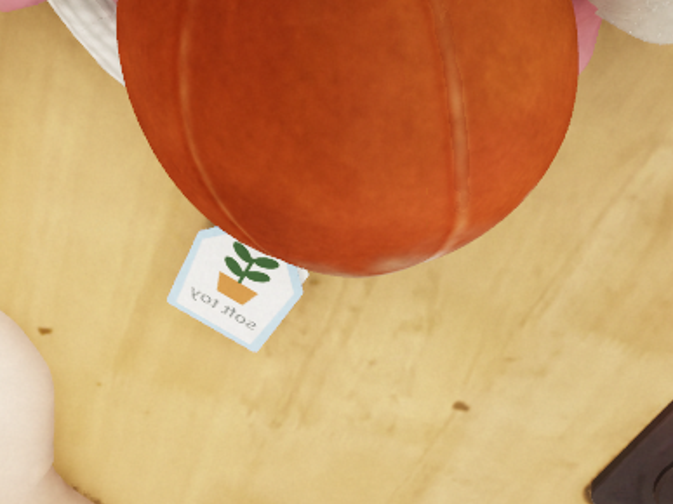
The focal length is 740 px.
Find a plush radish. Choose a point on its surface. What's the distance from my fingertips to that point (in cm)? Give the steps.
Where the fingertips would meet: pixel (344, 342), depth ≈ 9.1 cm
Plush radish: pixel (433, 96), depth ≈ 10.3 cm
Ahead = object depth − fingertip depth = 10.3 − 9.1 = 1.2 cm
Right of the fingertips ≈ 1.2 cm
Down from the fingertips ≈ -3.4 cm
Distance = √(ahead² + right² + down²) = √(1.2² + 1.2² + (-3.4)²) = 3.8 cm
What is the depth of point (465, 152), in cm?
10.9
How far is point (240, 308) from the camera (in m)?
0.22
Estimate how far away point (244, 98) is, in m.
0.10
